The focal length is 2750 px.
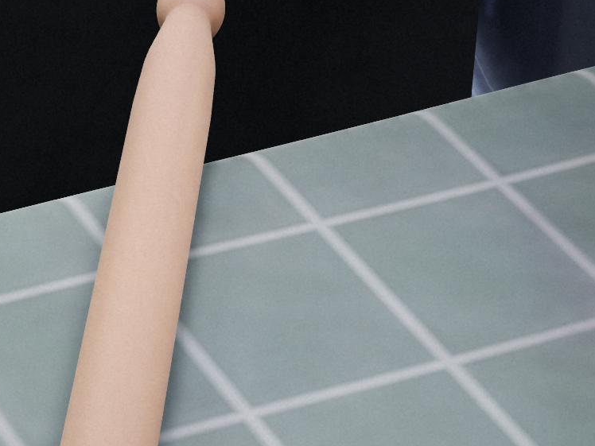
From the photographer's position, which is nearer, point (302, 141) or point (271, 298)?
point (271, 298)

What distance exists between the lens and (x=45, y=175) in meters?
0.659

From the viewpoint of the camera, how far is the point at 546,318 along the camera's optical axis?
19.33 inches

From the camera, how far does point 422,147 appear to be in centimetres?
53.9

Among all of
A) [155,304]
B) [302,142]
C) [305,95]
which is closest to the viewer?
[155,304]

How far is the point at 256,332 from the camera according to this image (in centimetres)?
48.2

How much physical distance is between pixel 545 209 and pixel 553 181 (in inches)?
0.40

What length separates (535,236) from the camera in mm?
513

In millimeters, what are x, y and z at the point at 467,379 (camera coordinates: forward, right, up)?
(474, 29, -27)

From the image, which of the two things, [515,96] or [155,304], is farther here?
[515,96]

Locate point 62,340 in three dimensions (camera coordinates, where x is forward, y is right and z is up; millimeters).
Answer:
(477, -41, -20)

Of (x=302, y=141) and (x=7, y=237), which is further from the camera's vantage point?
(x=302, y=141)

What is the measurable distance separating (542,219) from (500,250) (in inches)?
0.55

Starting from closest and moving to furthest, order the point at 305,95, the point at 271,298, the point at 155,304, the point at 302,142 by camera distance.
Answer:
the point at 155,304 < the point at 271,298 < the point at 302,142 < the point at 305,95

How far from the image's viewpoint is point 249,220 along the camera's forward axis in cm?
51.3

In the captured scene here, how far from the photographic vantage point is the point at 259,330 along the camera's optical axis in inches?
19.00

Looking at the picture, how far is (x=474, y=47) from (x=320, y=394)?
25.3cm

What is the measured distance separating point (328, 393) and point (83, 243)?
0.203 ft

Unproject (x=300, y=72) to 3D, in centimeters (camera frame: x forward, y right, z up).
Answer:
(68.2, 0.1, 3.7)

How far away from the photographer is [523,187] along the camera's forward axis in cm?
52.8

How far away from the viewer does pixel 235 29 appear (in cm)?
66.5

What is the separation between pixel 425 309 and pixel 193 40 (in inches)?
3.20

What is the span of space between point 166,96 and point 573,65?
0.981ft
